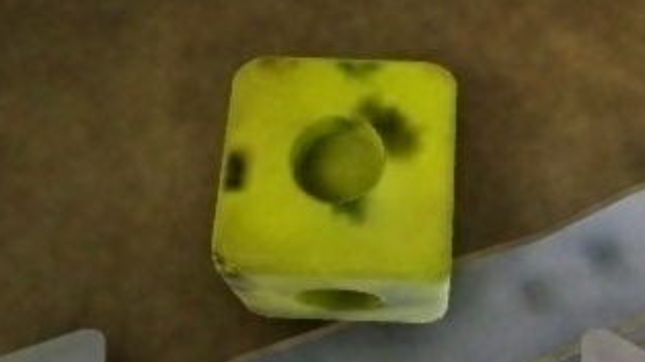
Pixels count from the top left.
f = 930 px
How broad is the yellow block near (x=292, y=194)? Use a full sentence.
A gripper closing on the yellow block near (x=292, y=194) needs an opening of about 35 millimetres.
How far is the yellow block near (x=292, y=194) from where the picture was taken? Use a full sentence.
Measured from the camera, the yellow block near (x=292, y=194) is 139 millimetres away.
